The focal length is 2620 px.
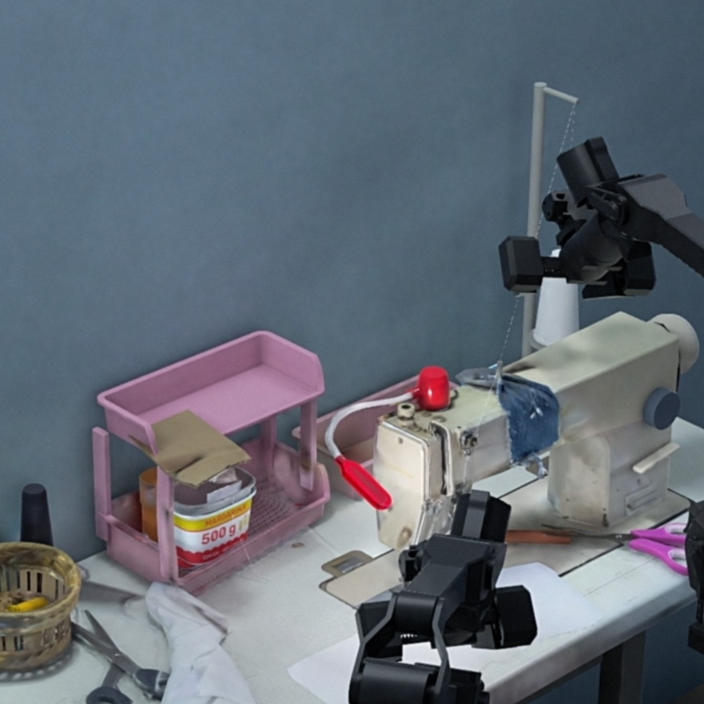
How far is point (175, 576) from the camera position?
3.008 meters

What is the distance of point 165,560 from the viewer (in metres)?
3.003

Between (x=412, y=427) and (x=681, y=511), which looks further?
(x=681, y=511)

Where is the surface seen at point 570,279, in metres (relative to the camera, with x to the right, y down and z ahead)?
(0.251, -0.084, 3.013)

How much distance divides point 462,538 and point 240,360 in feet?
1.976

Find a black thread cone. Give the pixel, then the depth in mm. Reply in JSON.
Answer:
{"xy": [33, 519], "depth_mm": 2978}

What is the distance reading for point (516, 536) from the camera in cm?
314.7

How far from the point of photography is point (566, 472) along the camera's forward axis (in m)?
3.192

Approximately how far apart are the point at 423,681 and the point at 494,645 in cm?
42.5

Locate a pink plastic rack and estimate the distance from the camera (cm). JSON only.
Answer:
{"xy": [237, 373], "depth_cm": 316.6}

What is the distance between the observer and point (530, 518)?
320.9 cm

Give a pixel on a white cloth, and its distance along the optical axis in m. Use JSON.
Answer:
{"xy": [197, 669], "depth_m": 2.847}

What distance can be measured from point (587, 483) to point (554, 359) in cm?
17.2

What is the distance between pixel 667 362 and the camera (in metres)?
3.164

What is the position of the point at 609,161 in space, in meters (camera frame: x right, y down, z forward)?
(0.289, -0.214, 2.949)

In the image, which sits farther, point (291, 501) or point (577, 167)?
point (291, 501)

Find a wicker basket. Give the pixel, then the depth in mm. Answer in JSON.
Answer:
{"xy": [48, 642], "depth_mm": 2900}

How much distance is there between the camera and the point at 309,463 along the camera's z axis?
10.448 feet

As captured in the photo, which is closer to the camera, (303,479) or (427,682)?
(427,682)

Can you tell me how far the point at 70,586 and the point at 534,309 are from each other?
86.0cm

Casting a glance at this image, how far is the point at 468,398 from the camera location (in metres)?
3.017
